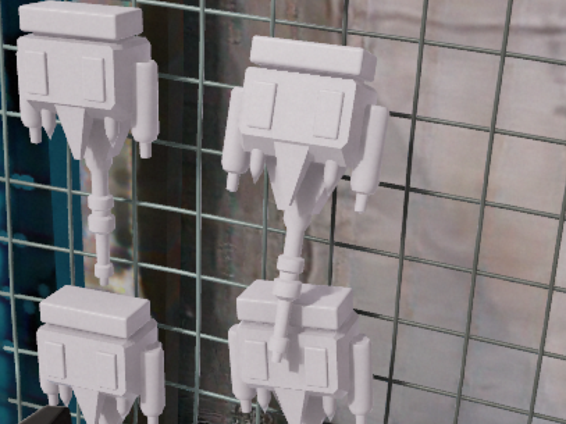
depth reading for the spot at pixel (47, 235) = 24.9 centimetres
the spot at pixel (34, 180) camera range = 24.6 centimetres
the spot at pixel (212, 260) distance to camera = 28.9 centimetres
